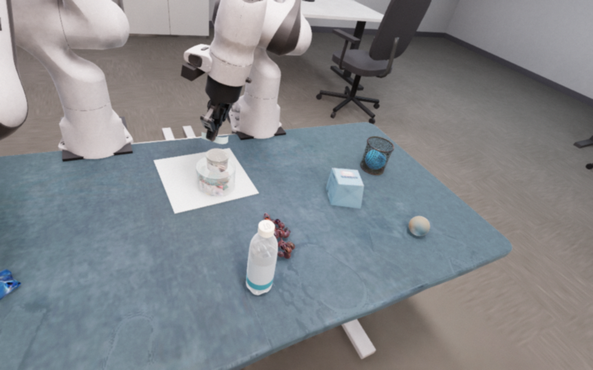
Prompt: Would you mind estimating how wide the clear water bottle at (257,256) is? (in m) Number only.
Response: 0.054

